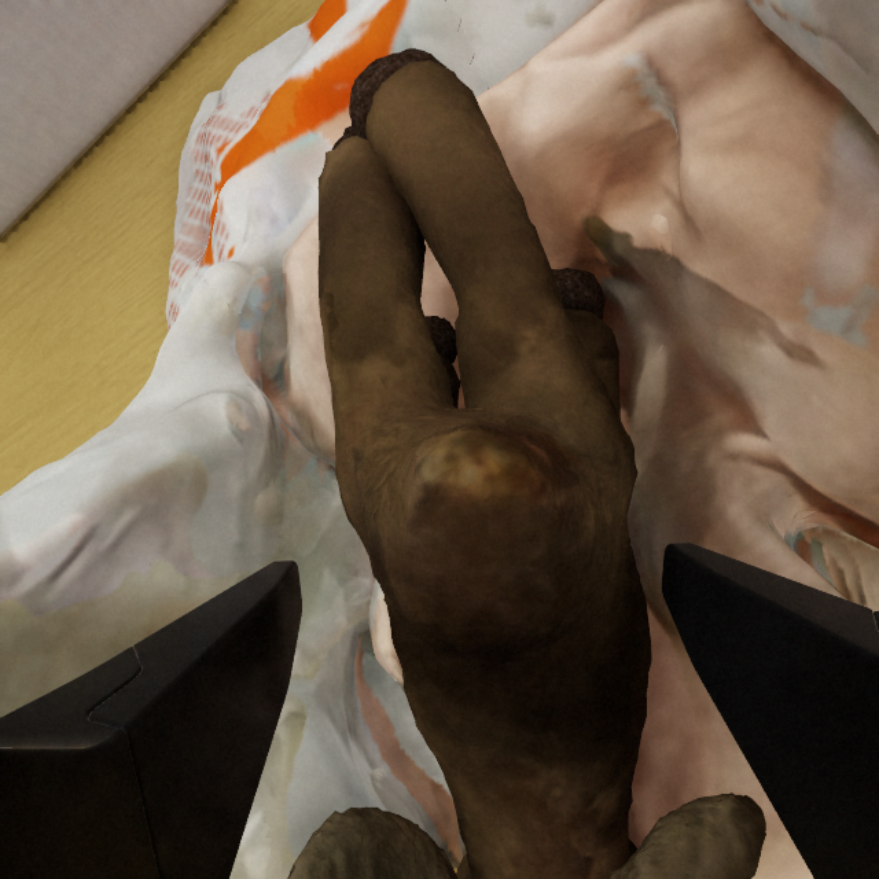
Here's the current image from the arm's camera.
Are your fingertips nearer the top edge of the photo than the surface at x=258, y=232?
No.

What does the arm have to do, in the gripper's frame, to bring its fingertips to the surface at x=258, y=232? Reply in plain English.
6.4 cm left, 6.5 cm up and 11.3 cm forward in the hand's frame.

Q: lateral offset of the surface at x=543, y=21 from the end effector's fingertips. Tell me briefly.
Close to 2.2 cm right.

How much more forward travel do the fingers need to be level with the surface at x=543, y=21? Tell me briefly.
8.3 cm in the pointing direction.

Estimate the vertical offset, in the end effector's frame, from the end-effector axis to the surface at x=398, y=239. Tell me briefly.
The gripper should go 6.0 cm up.

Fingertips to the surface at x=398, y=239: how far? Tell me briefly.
Something like 6.8 cm.

